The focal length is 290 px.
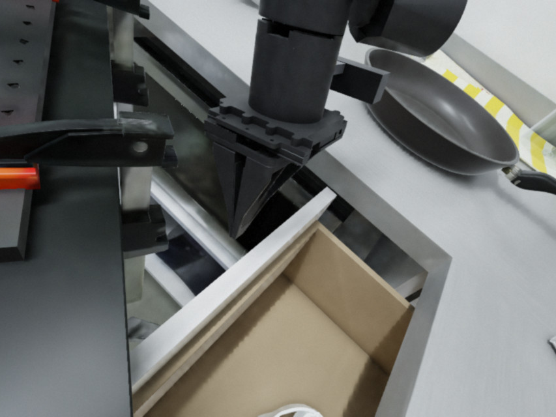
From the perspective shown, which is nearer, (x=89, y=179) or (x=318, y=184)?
(x=89, y=179)

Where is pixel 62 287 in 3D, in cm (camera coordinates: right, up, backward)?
(-9.9, -3.6, -14.1)

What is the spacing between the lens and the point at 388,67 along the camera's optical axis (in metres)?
0.584

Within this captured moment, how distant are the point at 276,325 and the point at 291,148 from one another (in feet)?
1.014

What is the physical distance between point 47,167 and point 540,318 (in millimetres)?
477

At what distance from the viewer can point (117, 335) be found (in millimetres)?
137

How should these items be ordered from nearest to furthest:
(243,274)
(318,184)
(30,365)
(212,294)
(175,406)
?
(30,365)
(212,294)
(243,274)
(175,406)
(318,184)

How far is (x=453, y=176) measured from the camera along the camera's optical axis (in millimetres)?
463

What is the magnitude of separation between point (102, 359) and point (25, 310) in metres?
0.039

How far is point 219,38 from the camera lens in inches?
17.43

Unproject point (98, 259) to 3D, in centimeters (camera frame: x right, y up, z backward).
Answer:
(-9.1, -2.6, -15.4)

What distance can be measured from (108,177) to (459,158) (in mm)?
428

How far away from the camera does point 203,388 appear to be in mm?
341

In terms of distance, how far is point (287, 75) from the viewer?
0.184m

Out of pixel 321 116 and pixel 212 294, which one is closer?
pixel 321 116

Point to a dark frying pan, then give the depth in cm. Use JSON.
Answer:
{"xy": [416, 115], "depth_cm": 39.3}

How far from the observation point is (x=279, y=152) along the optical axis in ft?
0.632

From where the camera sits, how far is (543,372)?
0.270 meters
